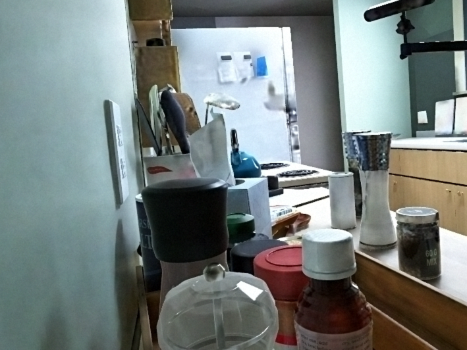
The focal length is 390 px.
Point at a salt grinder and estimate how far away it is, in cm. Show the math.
Pixel: (379, 228)
Endpoints: (372, 132), (377, 250)
Size in pixels = √((377 - 372)² + (250 - 132)²) = 118 px
Actual size ≈ 19.1 cm
Distance = focal length · actual size / size in pixels = 390 · 19.1 / 118 = 63.1 cm
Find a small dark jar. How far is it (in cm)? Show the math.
Pixel: (425, 266)
Endpoints: (397, 251), (440, 249)
Size in pixels = √((440 - 397)² + (251 - 249)²) = 43 px
Actual size ≈ 5.4 cm
Distance = focal length · actual size / size in pixels = 390 · 5.4 / 43 = 49.0 cm
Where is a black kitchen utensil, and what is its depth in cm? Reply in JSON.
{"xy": [177, 128], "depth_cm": 71.6}
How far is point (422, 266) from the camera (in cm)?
50.0
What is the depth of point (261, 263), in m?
0.253
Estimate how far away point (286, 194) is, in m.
1.171
